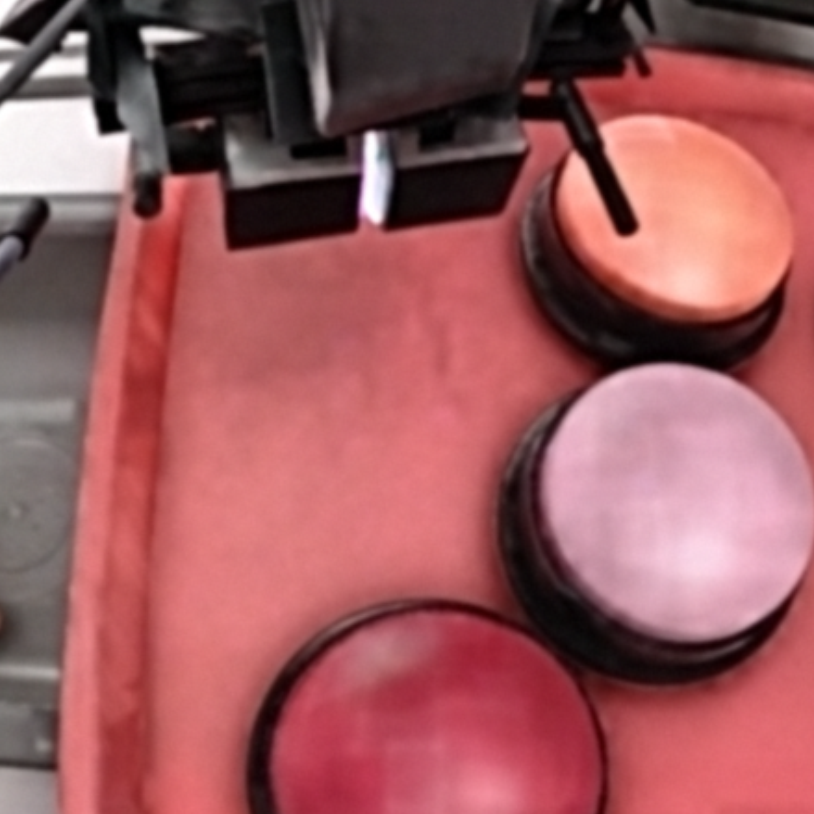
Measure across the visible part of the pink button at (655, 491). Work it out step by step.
Physical size ≈ 8.4 cm
Endpoints: (655, 363), (655, 687)
Apparent size = 687 - 363 = 324 px
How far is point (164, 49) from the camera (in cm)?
14.3
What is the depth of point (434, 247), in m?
0.287
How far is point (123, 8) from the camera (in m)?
0.128
